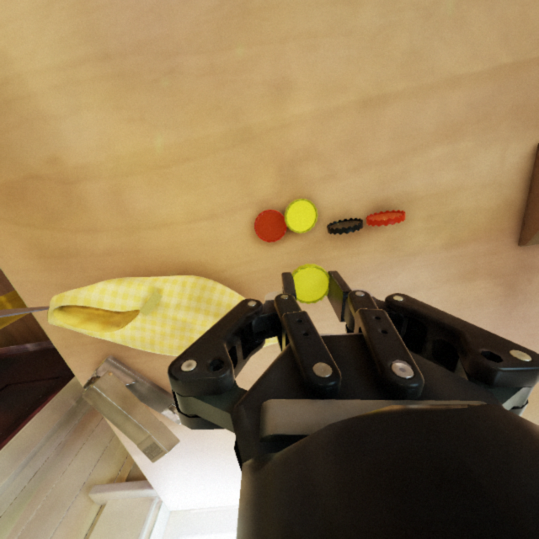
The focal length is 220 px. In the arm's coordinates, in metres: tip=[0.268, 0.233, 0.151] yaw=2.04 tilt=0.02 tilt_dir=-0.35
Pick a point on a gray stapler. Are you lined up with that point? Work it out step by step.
Gray stapler: at (128, 386)
Where the gripper would land: (299, 255)
Offset right in the image: about -0.224 m
Offset up in the image: about -0.175 m
Image right, in the arm's axes = (cos(yaw), sin(yaw)) = (cos(2.04), sin(2.04)) = (-0.452, 0.892)
Image up, in the arm's axes = (-sin(yaw), cos(yaw)) = (-0.892, -0.452)
Move = offset right * image right + offset up * image up = -0.224 * (-0.452, 0.892) + (-0.175) * (-0.892, -0.452) = (0.257, -0.121) m
Target = tip + move = (0.268, 0.233) + (0.257, -0.121) = (0.525, 0.112) m
Distance to move = sqrt(0.257^2 + (-0.121)^2) = 0.284 m
Lined up (within 0.02 m)? 0.284 >= 0.02, so no
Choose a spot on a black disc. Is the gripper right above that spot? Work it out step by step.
Black disc: at (352, 222)
Where the gripper would land: (299, 255)
Offset right in the image: about 0.047 m
Offset up in the image: about 0.035 m
Image right, in the arm's axes = (cos(yaw), sin(yaw)) = (cos(2.04), sin(2.04)) = (-0.452, 0.892)
Image up, in the arm's axes = (-sin(yaw), cos(yaw)) = (-0.892, -0.452)
Move = offset right * image right + offset up * image up = 0.047 * (-0.452, 0.892) + 0.035 * (-0.892, -0.452) = (-0.052, 0.026) m
Target = tip + move = (0.268, 0.233) + (-0.052, 0.026) = (0.216, 0.259) m
Distance to move = sqrt((-0.052)^2 + 0.026^2) = 0.058 m
Lined up (within 0.02 m)? 0.058 >= 0.02, so no
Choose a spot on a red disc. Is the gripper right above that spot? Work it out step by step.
Red disc: at (273, 219)
Where the gripper would land: (299, 255)
Offset right in the image: about -0.025 m
Offset up in the image: about 0.039 m
Image right, in the arm's axes = (cos(yaw), sin(yaw)) = (cos(2.04), sin(2.04)) = (-0.452, 0.892)
Image up, in the arm's axes = (-sin(yaw), cos(yaw)) = (-0.892, -0.452)
Move = offset right * image right + offset up * image up = -0.025 * (-0.452, 0.892) + 0.039 * (-0.892, -0.452) = (-0.023, -0.040) m
Target = tip + move = (0.268, 0.233) + (-0.023, -0.040) = (0.245, 0.193) m
Distance to move = sqrt((-0.023)^2 + (-0.040)^2) = 0.046 m
Lined up (within 0.02 m)? 0.046 >= 0.02, so no
